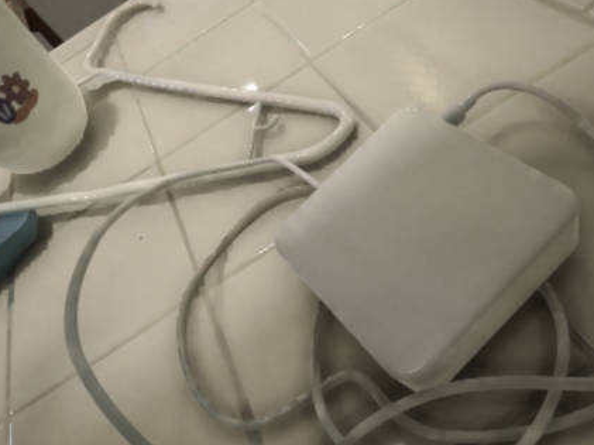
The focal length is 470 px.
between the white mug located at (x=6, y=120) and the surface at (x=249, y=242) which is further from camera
white mug located at (x=6, y=120)
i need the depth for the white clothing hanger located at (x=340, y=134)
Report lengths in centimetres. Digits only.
23.0
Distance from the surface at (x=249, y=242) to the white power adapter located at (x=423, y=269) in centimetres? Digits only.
9.9
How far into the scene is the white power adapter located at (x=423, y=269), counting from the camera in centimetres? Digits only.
14.8
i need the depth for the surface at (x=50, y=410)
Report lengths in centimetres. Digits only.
21.2
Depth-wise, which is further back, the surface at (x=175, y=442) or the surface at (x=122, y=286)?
surface at (x=122, y=286)
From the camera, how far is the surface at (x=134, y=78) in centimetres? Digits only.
34.2
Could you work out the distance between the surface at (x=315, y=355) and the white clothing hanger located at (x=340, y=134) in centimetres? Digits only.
10.9
